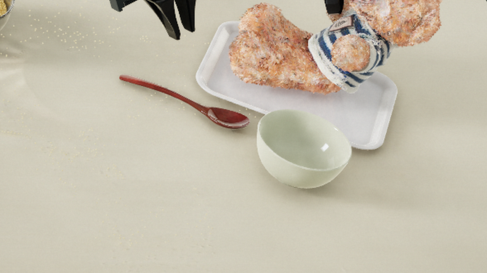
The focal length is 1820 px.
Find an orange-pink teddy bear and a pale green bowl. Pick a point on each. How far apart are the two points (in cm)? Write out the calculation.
Orange-pink teddy bear: pixel (257, 43), depth ≈ 238.0 cm
Pale green bowl: pixel (292, 143), depth ≈ 231.6 cm
Difference across the image ≈ 13.5 cm
Depth difference = 238.0 - 231.6 = 6.4 cm
Total distance = sqrt(difference across the image^2 + depth difference^2) = sqrt(13.5^2 + 6.4^2) = 14.9 cm
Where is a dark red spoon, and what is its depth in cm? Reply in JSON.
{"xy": [214, 115], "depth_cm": 233.4}
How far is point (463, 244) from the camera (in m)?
2.271
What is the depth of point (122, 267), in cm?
204.6
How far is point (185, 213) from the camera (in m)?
2.160
